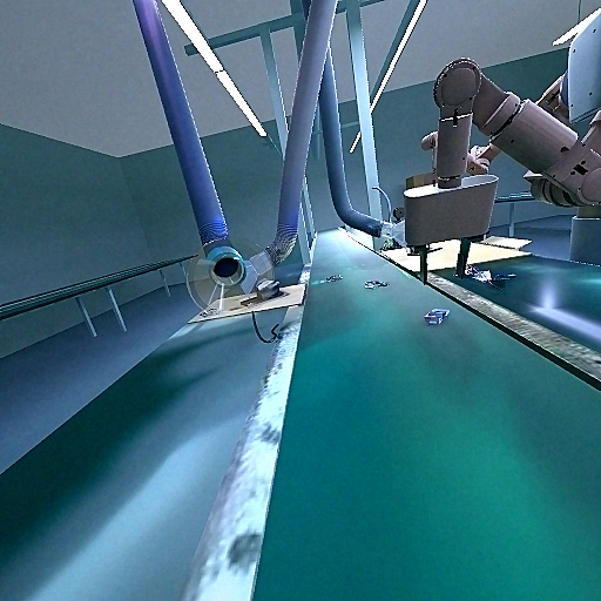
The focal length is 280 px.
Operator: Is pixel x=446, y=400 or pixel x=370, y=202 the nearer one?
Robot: pixel x=446, y=400
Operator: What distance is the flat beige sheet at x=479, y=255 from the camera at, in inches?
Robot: 41.0 inches
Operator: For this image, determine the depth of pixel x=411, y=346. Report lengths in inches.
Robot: 20.5 inches
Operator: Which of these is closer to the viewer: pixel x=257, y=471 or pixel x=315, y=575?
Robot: pixel x=315, y=575
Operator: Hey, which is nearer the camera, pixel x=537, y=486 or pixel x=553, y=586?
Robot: pixel x=553, y=586
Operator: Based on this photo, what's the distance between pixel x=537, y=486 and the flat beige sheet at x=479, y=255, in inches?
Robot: 38.5 inches
